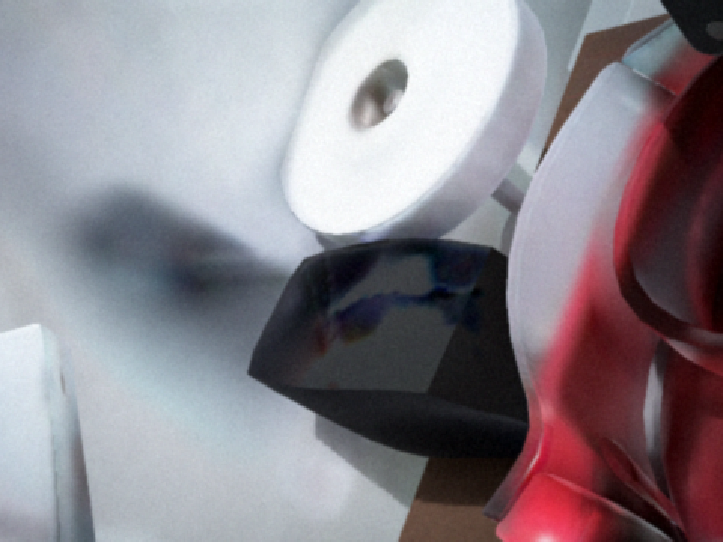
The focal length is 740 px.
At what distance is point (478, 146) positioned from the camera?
0.23 m

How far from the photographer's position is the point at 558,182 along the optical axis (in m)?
0.21

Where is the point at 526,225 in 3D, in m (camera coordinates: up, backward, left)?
(0.013, -0.206, -0.045)

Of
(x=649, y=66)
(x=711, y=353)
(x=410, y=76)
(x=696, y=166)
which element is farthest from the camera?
(x=410, y=76)

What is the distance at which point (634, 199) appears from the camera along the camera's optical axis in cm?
19.4

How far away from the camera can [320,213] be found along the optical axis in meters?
0.27

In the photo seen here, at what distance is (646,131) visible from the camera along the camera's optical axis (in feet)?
0.75

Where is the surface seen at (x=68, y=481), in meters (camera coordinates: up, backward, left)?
(-0.040, -0.138, 0.056)

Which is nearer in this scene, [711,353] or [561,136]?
[711,353]

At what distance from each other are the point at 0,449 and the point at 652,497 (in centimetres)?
13.7

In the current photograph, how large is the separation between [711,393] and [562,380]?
3.9 cm

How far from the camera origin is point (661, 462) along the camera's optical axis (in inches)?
8.50

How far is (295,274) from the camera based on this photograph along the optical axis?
27.9 centimetres

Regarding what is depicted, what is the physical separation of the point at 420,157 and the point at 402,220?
0.069ft

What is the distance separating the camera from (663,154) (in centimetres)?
20.0

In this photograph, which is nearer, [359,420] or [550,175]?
[550,175]

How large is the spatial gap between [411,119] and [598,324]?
0.09m

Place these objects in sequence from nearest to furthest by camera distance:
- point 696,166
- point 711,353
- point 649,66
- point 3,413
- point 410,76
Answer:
1. point 3,413
2. point 711,353
3. point 696,166
4. point 649,66
5. point 410,76

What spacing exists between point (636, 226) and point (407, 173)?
77 millimetres

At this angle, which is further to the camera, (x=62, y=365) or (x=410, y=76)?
(x=410, y=76)

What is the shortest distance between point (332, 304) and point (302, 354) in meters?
0.02

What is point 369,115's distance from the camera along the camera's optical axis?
0.28 m

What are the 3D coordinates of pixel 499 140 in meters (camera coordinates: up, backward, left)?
(0.041, -0.233, -0.043)
